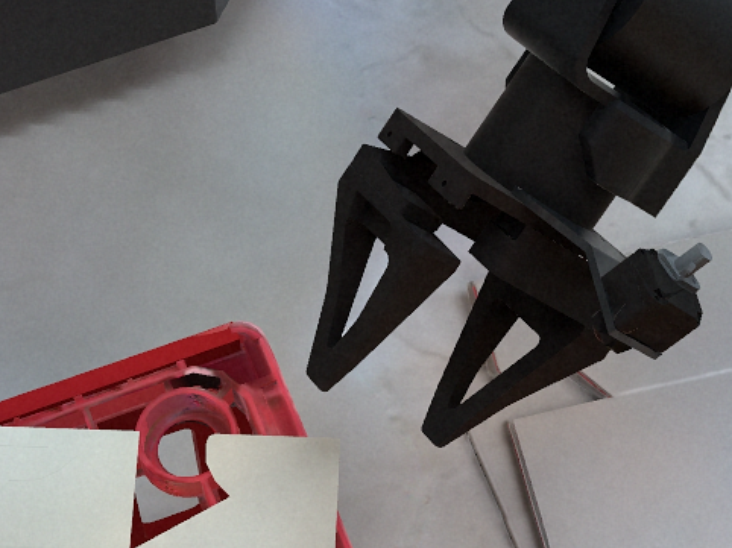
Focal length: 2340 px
i need the depth for the point at (395, 293)
Report lengths in centimetres. Use a full sentence. Looking through the camera, the point at (395, 293) is about 83.8 centimetres away.
i need the depth for the point at (64, 539)
Report lengths in centimetres. Use a full sentence. Looking through the camera, the point at (64, 539) is about 90.7 centimetres away.
i need the depth for the point at (634, 47)
Report lengths in centimetres. Use a full sentence. Looking through the camera, the point at (634, 47) is about 83.5 centimetres away.
i need the depth for the point at (582, 220)
Report lengths in centimetres. Use a full sentence. Looking through the camera, the point at (582, 220) is about 85.9 centimetres away.
i need the depth for the point at (453, 193)
Report lengths in centimetres. Use a full sentence. Looking through the camera, the point at (453, 193) is about 82.5 centimetres away.
i need the depth for the point at (644, 178)
Report lengths in centimetres. Use a full sentence. Looking through the camera, the point at (644, 178) is about 85.8 centimetres away.
